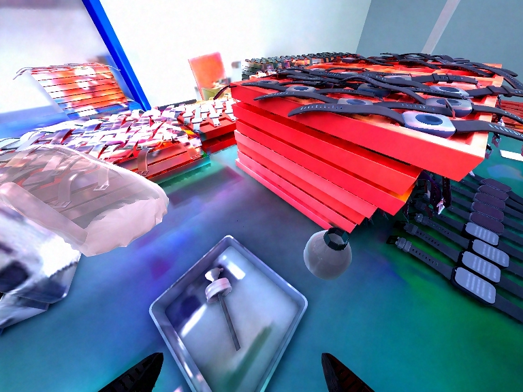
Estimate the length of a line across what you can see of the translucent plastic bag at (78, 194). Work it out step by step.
Actual span ≈ 13.5 cm
Endpoints: (62, 237), (94, 156)
Span in pixels = √((94 − 62)² + (237 − 156)²) = 87 px
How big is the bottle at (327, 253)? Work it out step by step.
Actual span ≈ 7.8 cm
Endpoints: (324, 230), (331, 280)
Span in pixels = √((331 − 324)² + (280 − 230)²) = 50 px
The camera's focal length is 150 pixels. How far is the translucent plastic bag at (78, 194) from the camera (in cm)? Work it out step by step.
Depth = focal length × actual span / span in pixels = 150 × 13.5 / 87 = 23.3 cm
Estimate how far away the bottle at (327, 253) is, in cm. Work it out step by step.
Depth = focal length × actual span / span in pixels = 150 × 7.8 / 50 = 23.4 cm
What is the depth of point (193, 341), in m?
0.20
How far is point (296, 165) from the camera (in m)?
0.28
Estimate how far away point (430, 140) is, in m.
0.14
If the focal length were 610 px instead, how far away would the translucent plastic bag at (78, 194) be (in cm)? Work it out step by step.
Depth = focal length × actual span / span in pixels = 610 × 13.5 / 87 = 94.7 cm
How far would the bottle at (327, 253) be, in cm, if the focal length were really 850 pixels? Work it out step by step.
Depth = focal length × actual span / span in pixels = 850 × 7.8 / 50 = 132.6 cm
